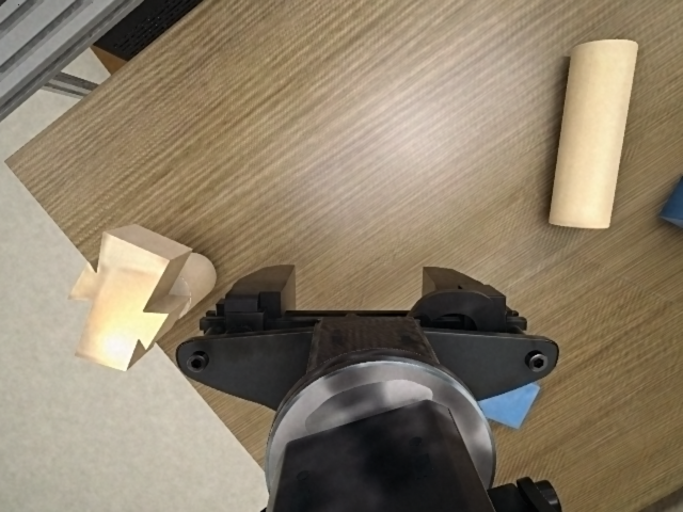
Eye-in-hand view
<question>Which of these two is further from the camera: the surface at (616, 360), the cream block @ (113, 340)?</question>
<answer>surface at (616, 360)</answer>
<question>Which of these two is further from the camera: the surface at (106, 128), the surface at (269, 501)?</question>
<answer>surface at (106, 128)</answer>
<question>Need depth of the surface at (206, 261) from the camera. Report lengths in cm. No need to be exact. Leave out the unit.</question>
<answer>27</answer>
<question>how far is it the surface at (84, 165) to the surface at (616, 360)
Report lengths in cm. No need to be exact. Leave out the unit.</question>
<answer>35</answer>
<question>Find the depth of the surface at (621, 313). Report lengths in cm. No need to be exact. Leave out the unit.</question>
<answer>28</answer>
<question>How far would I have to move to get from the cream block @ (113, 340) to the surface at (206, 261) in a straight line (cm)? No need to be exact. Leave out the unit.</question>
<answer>8</answer>
